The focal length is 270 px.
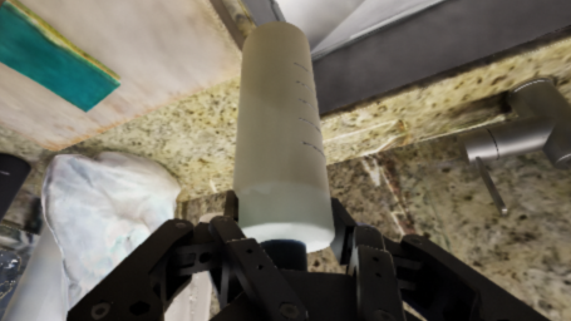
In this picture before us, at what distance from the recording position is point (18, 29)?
226 millimetres

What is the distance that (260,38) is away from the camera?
21.8 cm

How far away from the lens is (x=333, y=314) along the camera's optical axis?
8.3 centimetres

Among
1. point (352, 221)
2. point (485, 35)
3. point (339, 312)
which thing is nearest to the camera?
point (339, 312)

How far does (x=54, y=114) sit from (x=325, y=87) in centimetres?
40.9

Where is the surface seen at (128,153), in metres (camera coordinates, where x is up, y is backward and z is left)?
(0.013, -0.476, 0.295)

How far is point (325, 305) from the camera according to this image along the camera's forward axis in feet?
0.284

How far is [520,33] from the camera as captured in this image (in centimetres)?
37.5

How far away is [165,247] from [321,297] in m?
0.057

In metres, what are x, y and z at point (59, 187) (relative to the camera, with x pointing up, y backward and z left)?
(-0.045, -0.415, 0.383)

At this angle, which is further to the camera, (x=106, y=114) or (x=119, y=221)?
(x=119, y=221)

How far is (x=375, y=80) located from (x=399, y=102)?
0.052m

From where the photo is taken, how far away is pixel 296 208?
14.0 centimetres

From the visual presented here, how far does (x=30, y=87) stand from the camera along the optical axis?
0.296 m

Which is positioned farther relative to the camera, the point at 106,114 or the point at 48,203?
the point at 48,203

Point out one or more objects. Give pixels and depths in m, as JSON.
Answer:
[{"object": "faucet", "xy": [541, 126], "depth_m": 0.360}, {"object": "white bottle", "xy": [264, 174], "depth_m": 0.150}]

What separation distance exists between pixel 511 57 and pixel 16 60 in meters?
0.554

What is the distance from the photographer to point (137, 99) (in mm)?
325
